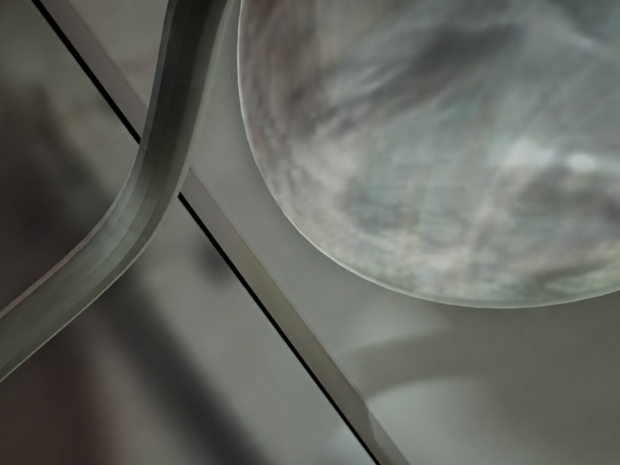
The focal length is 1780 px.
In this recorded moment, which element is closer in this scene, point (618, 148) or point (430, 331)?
point (618, 148)

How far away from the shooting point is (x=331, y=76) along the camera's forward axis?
13.53 inches

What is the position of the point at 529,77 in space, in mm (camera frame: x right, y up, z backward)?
(40, 28, -321)

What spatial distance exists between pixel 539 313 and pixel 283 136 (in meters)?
0.084

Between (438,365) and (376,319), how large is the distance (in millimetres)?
17

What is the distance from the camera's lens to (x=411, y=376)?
38.3 cm

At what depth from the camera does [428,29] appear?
0.340 metres

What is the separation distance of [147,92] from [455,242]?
0.113 metres

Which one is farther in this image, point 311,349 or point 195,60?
point 311,349

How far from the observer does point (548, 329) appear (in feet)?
1.288

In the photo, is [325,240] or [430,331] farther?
[430,331]

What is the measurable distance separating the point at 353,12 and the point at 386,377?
0.081 m

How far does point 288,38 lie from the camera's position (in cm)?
35.6

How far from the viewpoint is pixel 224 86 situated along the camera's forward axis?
40.0cm

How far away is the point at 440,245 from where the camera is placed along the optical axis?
308 millimetres

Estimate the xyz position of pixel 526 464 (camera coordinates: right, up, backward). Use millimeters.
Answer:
(46, -50, -381)

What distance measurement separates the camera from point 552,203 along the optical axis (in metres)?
0.306
